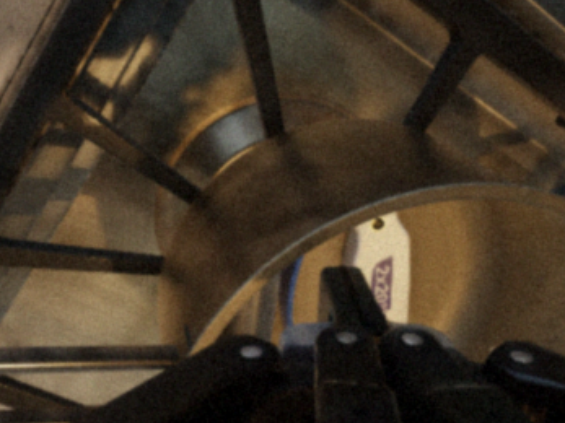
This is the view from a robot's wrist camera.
Looking at this photo, what's the depth of the spot at (451, 308)? -> 32.8 cm
Is the spot at (41, 174) nearer than 20 cm to the camera or not? -> no
need distance the spot at (30, 295) to the spot at (451, 308) -> 22.6 cm
Need depth of the spot at (411, 34) from the camera. -> 34.7 cm
